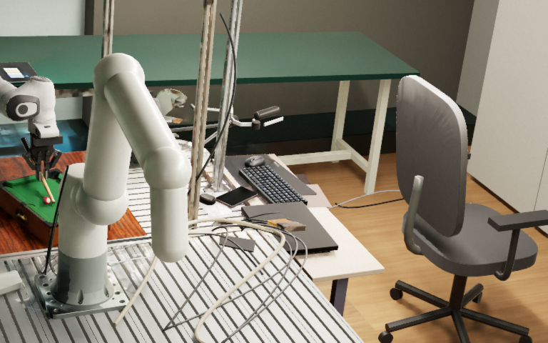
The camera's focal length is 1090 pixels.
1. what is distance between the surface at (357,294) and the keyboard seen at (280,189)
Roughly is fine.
103 cm.
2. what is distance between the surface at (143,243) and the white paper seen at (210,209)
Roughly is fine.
45 cm.
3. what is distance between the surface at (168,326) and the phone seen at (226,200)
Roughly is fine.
92 cm.
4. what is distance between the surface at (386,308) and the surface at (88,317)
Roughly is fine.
200 cm.
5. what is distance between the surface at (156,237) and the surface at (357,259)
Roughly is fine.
134 cm.
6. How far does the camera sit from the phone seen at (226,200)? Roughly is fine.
378 cm.
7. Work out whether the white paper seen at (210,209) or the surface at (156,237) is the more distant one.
The white paper seen at (210,209).
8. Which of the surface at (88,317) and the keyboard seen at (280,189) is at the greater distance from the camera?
The keyboard seen at (280,189).
